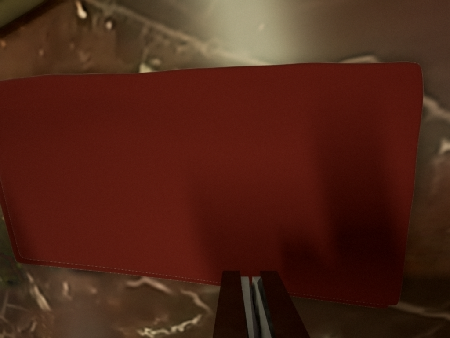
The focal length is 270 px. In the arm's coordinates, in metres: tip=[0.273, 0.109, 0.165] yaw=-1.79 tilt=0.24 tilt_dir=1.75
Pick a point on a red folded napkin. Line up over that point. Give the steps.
Red folded napkin: pixel (223, 154)
Spot straight below the gripper: (268, 196)
Gap right in the picture ≈ -0.024 m
Gap up in the picture ≈ 0.021 m
Picture right, in the arm's axes = (cos(yaw), sin(yaw)) = (cos(-1.79), sin(-1.79)) = (-0.217, -0.976)
Picture up, in the arm's axes = (-sin(yaw), cos(yaw)) = (0.976, -0.217)
Move = gap right · picture right + gap up · picture up = -0.024 · (-0.217, -0.976) + 0.021 · (0.976, -0.217) = (0.026, 0.019) m
New position = tip + move = (0.273, 0.109) + (0.026, 0.019) = (0.299, 0.128) m
Distance to move = √(0.026² + 0.019²) = 0.032 m
Lined up to begin with (within 0.02 m)? 0.032 ≥ 0.02, so no
